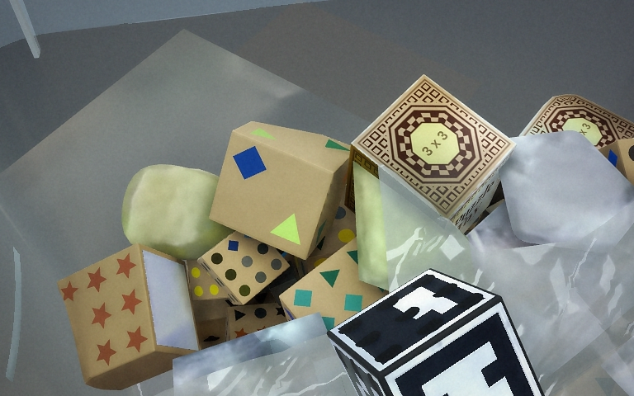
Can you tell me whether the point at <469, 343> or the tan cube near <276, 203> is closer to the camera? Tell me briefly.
The point at <469, 343> is the nearer one.
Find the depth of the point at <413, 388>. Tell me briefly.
I'd estimate 22.7 cm.
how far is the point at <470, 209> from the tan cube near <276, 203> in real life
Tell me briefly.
It's about 10.6 cm.
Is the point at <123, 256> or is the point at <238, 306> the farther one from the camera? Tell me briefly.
The point at <238, 306> is further.
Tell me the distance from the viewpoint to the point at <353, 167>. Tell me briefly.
It's 33.9 cm away.
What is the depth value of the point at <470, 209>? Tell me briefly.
Its depth is about 34.8 cm.
